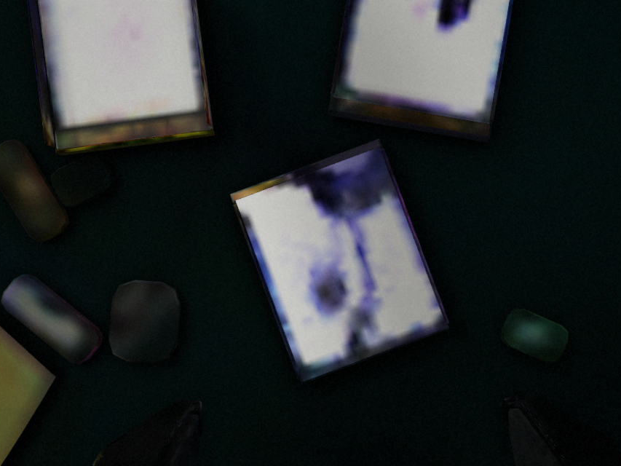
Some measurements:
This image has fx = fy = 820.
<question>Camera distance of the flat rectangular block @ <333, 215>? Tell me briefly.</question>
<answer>Close to 5.3 in.</answer>
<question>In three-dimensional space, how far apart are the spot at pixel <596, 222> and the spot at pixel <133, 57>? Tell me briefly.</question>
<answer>Just about 3.3 in.</answer>
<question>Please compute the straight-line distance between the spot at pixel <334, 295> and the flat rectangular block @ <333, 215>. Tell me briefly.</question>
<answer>Somewhere around 0.5 in.</answer>
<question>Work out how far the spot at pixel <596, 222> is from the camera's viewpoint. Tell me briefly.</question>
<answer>I'd say 5.5 in.</answer>
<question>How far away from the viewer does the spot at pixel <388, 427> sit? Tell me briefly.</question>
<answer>It's roughly 5.5 in from the lens.</answer>
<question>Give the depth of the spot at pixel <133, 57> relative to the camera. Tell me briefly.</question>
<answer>I'd say 5.4 in.</answer>
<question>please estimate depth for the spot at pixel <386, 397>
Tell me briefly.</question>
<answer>It's about 5.5 in away.</answer>
